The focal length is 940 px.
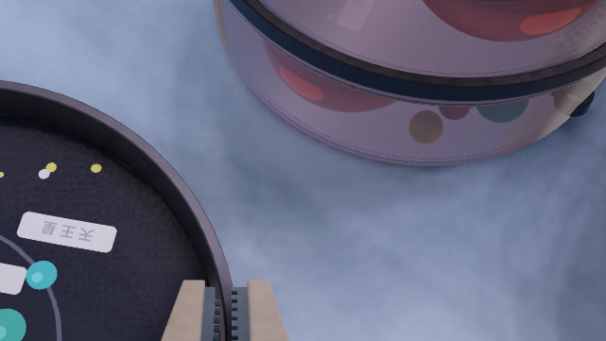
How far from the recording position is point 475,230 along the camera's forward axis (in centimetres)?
24.5

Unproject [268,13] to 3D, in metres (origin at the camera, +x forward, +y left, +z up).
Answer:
(0.219, 0.008, 0.037)

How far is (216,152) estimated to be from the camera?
25.2 centimetres

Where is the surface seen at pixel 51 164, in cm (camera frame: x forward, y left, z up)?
(20.7, 5.7, 0.1)

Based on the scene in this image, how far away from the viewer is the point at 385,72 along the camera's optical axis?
0.697 ft

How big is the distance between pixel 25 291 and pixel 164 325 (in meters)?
0.030

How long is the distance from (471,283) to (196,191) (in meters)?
0.074

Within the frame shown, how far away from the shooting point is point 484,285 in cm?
23.7

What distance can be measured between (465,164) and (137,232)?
0.097 metres

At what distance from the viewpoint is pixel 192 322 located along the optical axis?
160 millimetres

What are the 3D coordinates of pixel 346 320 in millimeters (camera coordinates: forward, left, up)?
(230, -10, -36)

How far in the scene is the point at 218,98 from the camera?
26.1cm

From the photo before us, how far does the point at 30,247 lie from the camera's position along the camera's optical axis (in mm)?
196

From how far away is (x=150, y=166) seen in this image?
0.202m

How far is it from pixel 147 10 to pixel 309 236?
8.7cm

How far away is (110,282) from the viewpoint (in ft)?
0.635

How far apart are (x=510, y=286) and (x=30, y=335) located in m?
0.118
